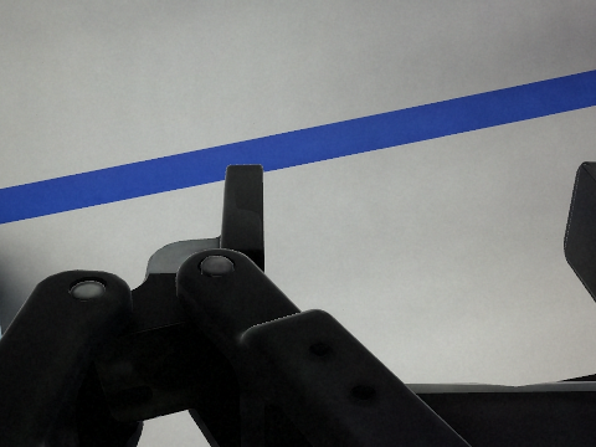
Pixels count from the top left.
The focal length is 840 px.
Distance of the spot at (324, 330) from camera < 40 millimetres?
no

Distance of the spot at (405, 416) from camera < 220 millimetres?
yes

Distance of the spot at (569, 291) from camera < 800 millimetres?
yes

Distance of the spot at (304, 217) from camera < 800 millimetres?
yes

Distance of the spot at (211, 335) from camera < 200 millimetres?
yes

